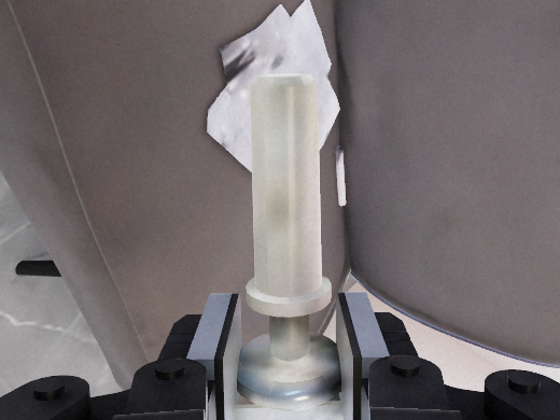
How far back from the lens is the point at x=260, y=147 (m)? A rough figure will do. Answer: 0.13 meters.
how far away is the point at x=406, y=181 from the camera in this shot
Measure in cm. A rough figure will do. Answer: 120 centimeters.
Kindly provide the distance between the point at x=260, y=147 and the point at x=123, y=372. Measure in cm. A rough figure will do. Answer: 118 centimeters.
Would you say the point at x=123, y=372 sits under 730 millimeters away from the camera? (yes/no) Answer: No.
